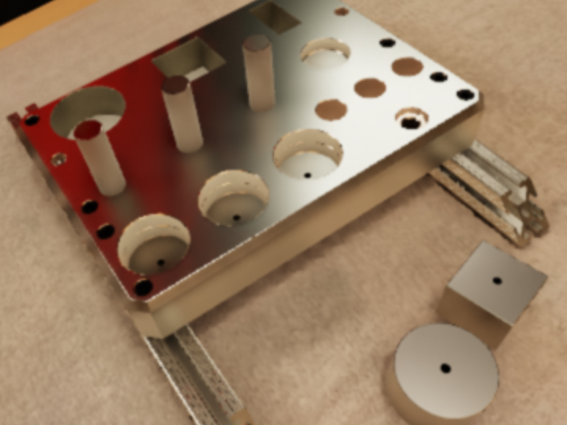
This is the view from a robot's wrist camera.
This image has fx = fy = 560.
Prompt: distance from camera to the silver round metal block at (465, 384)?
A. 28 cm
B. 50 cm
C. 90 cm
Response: A.

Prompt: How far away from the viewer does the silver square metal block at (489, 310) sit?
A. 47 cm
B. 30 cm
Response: B.

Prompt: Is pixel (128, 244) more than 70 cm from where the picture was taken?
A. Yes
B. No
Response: B.

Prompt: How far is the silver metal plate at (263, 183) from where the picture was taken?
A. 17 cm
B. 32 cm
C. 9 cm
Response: B.

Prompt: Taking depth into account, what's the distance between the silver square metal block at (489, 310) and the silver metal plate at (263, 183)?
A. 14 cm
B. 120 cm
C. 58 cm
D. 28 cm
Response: A.

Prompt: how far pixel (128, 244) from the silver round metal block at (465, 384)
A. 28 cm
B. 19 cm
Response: B.

